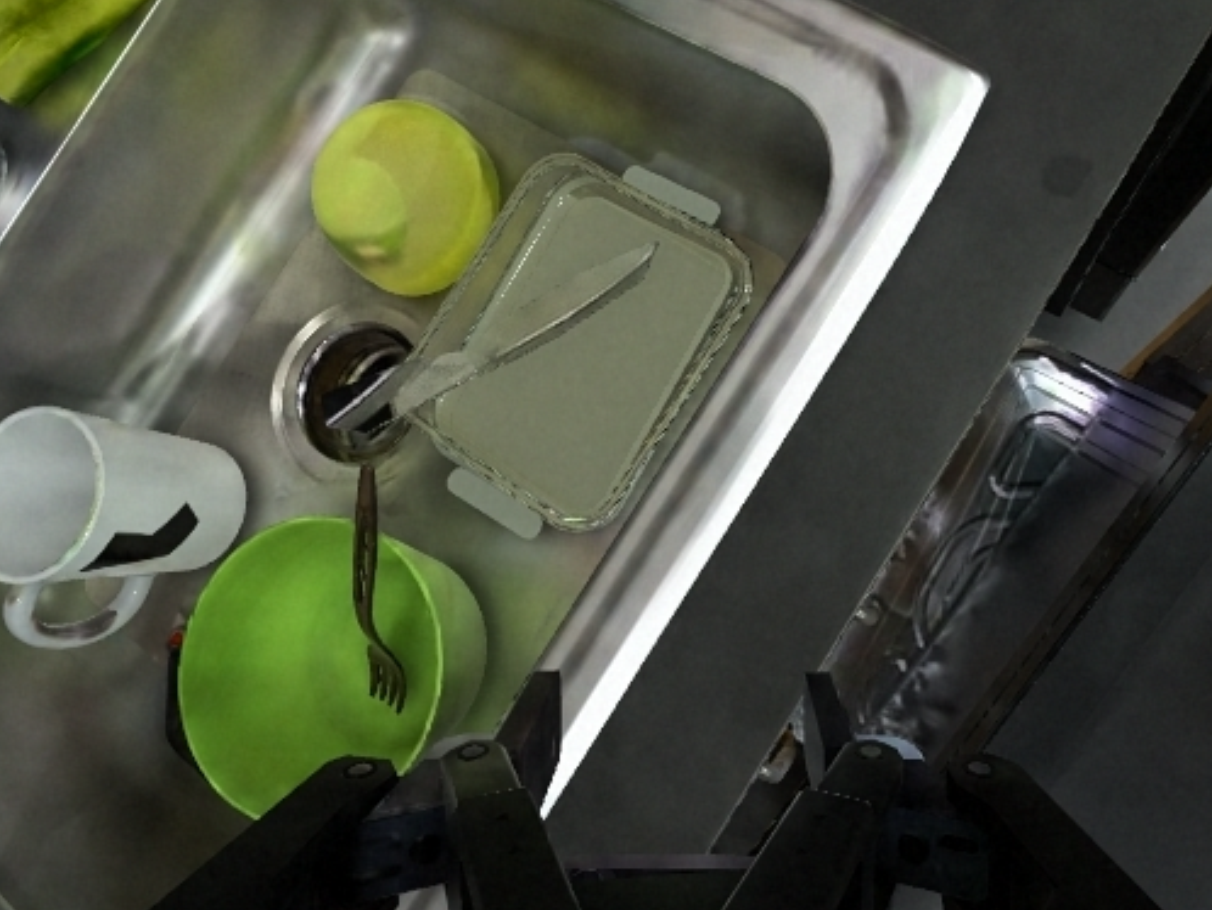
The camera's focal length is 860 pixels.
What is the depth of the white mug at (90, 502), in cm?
49.9
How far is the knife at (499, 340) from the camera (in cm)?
47.5
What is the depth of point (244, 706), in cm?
44.2
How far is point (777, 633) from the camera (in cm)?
31.6
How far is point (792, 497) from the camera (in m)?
0.324
